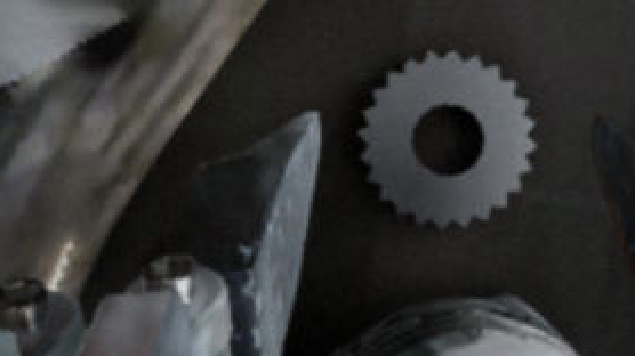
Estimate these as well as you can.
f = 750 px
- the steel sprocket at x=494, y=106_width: 3.7 cm
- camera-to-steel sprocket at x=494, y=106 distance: 16.5 cm
